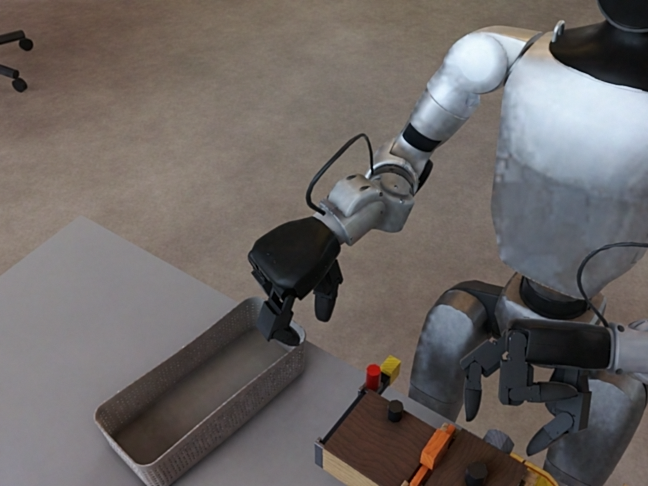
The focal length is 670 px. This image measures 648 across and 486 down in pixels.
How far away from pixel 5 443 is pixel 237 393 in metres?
0.275

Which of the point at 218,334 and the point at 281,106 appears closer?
the point at 218,334

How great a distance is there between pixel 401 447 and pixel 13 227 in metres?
1.865

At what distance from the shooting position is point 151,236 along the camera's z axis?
2102 millimetres

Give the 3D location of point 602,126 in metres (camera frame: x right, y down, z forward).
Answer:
(0.284, -0.118, 0.679)

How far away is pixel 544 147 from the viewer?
72.4 cm

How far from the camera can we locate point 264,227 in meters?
2.131

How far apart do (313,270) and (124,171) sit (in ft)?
5.921

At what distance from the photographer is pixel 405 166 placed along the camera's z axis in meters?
0.827

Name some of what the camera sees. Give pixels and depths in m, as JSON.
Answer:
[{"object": "grey brown container", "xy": [230, 378], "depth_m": 0.815}, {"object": "peg", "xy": [375, 374], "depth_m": 0.669}]

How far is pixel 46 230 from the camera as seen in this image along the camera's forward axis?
212.3 centimetres

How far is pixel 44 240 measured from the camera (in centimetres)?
208.9

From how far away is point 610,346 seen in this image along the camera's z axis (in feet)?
1.863

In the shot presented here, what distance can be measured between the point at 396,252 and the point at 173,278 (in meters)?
1.184

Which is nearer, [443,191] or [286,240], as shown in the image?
[286,240]

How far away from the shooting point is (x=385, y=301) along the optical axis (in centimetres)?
189.9

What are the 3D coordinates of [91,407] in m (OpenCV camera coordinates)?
(-0.276, 0.195, 0.790)

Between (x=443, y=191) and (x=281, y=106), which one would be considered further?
(x=281, y=106)
